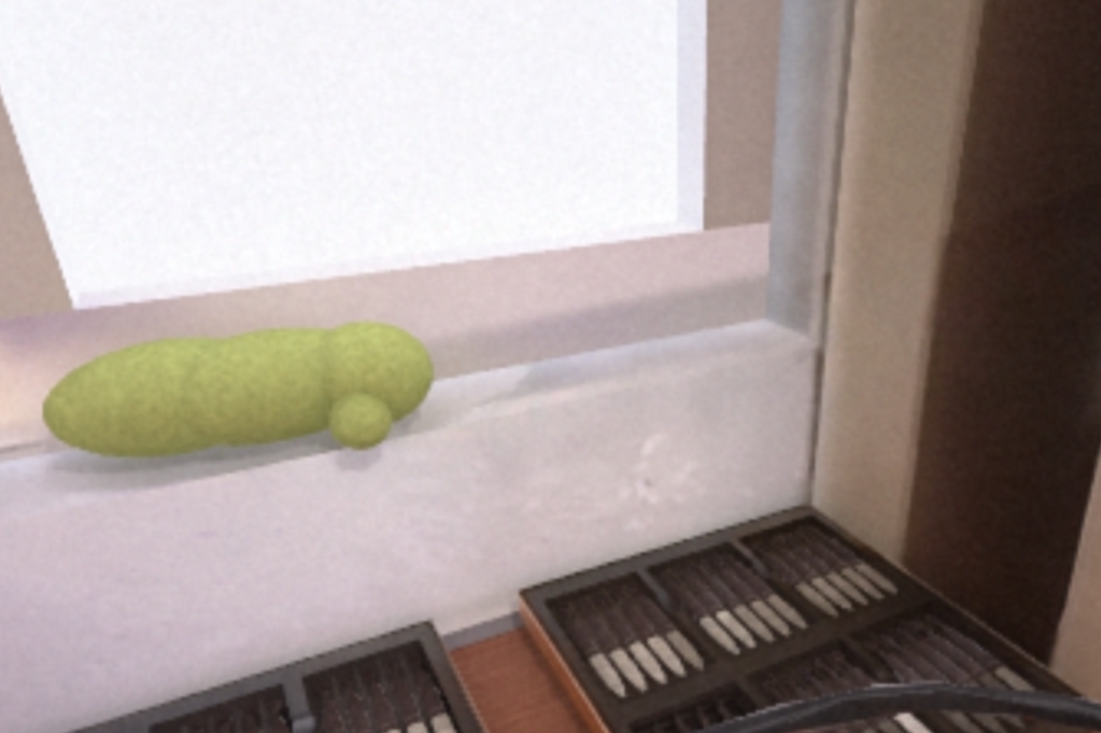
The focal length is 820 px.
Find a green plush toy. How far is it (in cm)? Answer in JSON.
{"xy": [294, 386], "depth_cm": 39.5}
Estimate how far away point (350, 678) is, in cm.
43.8
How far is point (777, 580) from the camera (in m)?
0.504
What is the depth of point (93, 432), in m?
0.373
